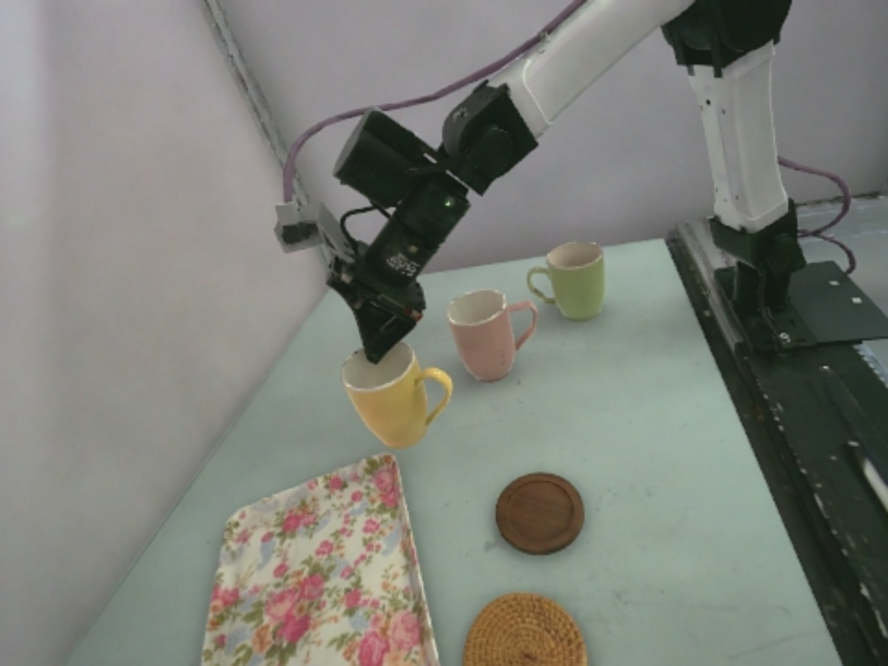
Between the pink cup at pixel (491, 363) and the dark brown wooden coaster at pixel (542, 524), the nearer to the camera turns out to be the dark brown wooden coaster.
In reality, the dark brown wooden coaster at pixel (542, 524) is 9.0 cm wide.
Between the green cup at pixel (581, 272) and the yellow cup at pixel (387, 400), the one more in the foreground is the yellow cup.
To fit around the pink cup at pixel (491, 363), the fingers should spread 11.8 cm.
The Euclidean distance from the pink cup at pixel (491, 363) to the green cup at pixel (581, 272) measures 18.5 cm.
